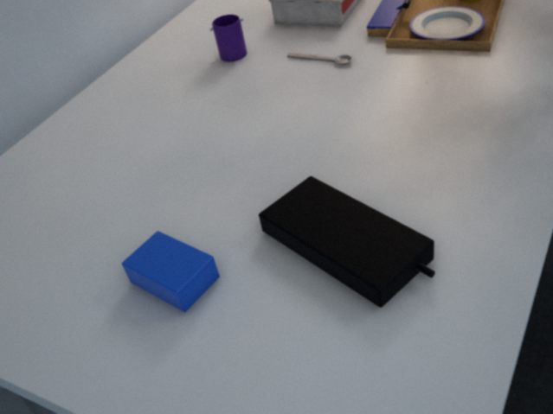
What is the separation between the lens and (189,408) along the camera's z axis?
57.3 cm

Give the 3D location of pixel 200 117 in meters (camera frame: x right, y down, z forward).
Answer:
(-0.120, -0.141, 0.958)

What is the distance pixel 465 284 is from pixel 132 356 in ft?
1.151

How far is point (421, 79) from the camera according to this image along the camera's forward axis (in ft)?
3.070

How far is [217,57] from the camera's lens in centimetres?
110.1

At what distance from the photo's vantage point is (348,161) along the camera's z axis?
2.672 feet

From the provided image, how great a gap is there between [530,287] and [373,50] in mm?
547

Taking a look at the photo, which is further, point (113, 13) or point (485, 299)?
point (113, 13)

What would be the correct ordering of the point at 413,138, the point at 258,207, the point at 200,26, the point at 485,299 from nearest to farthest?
1. the point at 485,299
2. the point at 258,207
3. the point at 413,138
4. the point at 200,26

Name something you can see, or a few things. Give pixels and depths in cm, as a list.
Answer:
- plate [463, 18]: 104.4 cm
- laptop charger [394, 249]: 64.1 cm
- blue block [190, 267]: 66.2 cm
- beaker [222, 27]: 103.7 cm
- spoon [346, 59]: 101.5 cm

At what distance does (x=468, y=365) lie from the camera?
1.837 feet

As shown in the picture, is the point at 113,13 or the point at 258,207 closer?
the point at 258,207

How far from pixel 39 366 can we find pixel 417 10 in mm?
862

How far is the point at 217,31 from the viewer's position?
1.046 meters

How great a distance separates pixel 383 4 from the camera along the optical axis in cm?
110.8

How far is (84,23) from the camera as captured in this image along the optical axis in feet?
3.489

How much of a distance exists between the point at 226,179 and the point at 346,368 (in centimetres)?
34.2

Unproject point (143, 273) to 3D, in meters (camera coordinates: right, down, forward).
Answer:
(-0.146, 0.073, 0.667)
